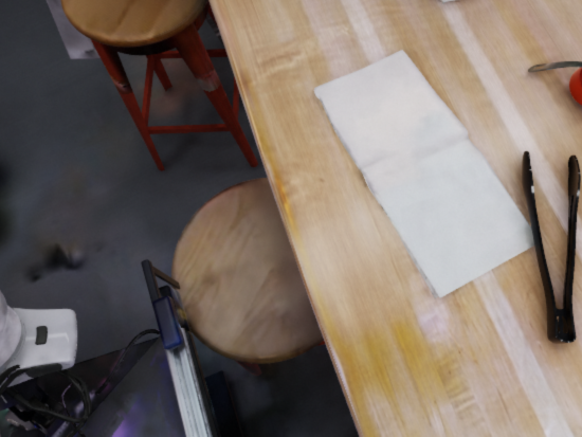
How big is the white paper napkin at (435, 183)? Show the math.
Real size ≈ 30.9 cm
Endpoints: (365, 66), (487, 271)
Size in pixels = sqrt((487 - 365)^2 + (271 - 66)^2) = 239 px
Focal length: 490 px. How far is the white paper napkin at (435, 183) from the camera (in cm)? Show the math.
Depth = focal length * real size / size in pixels = 490 * 30.9 / 239 = 63.4 cm
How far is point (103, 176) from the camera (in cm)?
163.3
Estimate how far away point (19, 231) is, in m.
1.555
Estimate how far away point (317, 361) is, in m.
1.432
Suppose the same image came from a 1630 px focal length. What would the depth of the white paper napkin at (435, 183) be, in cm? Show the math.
Depth = focal length * real size / size in pixels = 1630 * 30.9 / 239 = 210.7 cm
